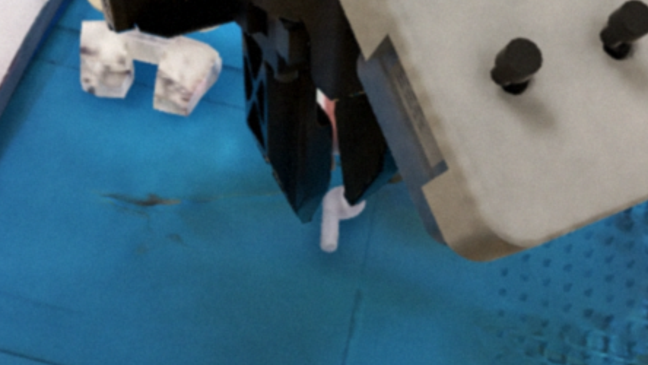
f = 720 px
**Question:** Of pixel <270, 72> and pixel <562, 317>, which sits deeper in the scene?
a) pixel <562, 317>
b) pixel <270, 72>
**Answer:** a

**Question:** What's the range from the camera to pixel <41, 205>?
a) 0.380 m
b) 0.257 m
**Answer:** b

**Question:** Camera-to-pixel <508, 364> range?
a) 0.028 m
b) 0.122 m
c) 0.254 m
d) 0.058 m
**Answer:** c

**Question:** Is pixel <257, 241> less than 0.52 m away from where the picture was taken?
a) Yes
b) No
**Answer:** a

**Question:** Is pixel <423, 351> more than 0.6 m from where the picture was taken?
a) No
b) Yes
**Answer:** a

**Question:** depth of pixel <123, 337>
a) 0.237 m
b) 0.457 m
**Answer:** a

